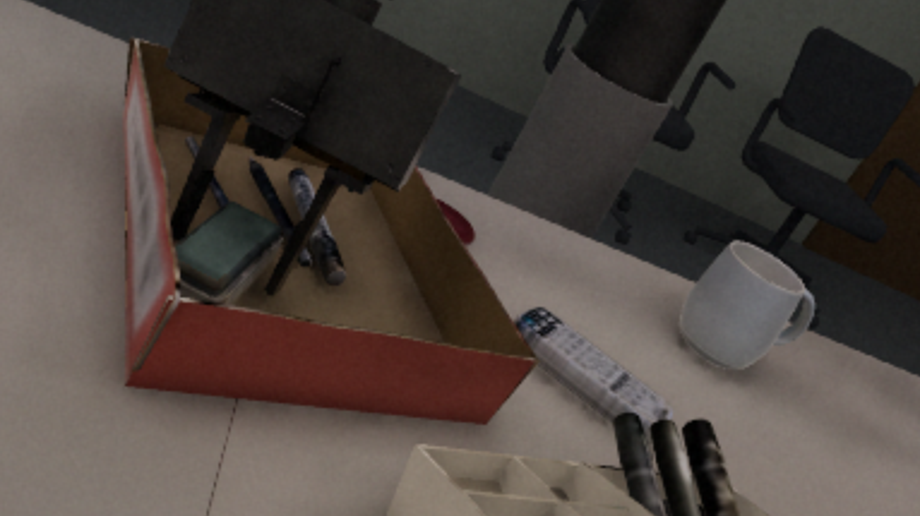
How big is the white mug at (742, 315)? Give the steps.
Real size ≈ 12.8 cm
Opposite edges: (706, 362), (784, 264)
Size in pixels = √((784 - 706)² + (362 - 264)²) = 125 px
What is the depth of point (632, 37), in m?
1.118
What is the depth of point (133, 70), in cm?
69.6
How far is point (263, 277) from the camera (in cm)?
64.0
